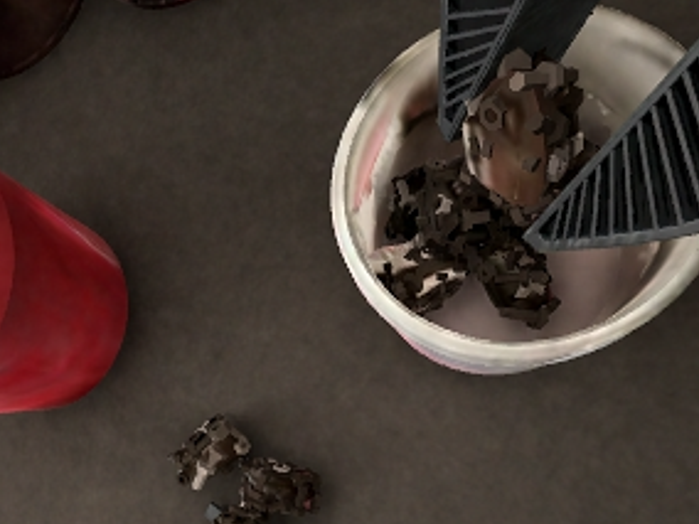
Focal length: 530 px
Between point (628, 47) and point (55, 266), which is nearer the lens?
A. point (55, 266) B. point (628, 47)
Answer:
B.
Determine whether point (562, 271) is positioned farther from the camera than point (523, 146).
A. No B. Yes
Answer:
B.
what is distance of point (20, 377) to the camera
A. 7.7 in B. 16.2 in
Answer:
A.
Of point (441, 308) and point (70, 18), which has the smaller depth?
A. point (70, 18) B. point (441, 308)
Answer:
B.
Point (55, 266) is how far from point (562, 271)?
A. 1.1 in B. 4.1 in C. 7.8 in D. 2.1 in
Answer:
C.
